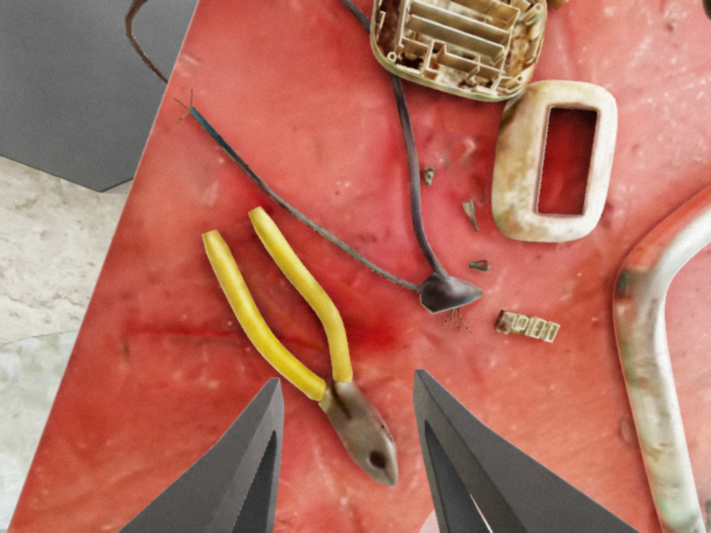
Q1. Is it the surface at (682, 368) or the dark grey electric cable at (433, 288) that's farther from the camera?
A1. surface at (682, 368)

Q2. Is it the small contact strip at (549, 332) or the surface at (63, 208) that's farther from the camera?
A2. surface at (63, 208)

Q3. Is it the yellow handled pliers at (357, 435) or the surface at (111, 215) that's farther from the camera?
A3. surface at (111, 215)

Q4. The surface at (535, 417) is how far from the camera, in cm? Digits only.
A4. 22.1

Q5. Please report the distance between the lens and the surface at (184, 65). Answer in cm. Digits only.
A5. 16.5

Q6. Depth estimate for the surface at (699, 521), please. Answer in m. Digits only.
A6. 0.222

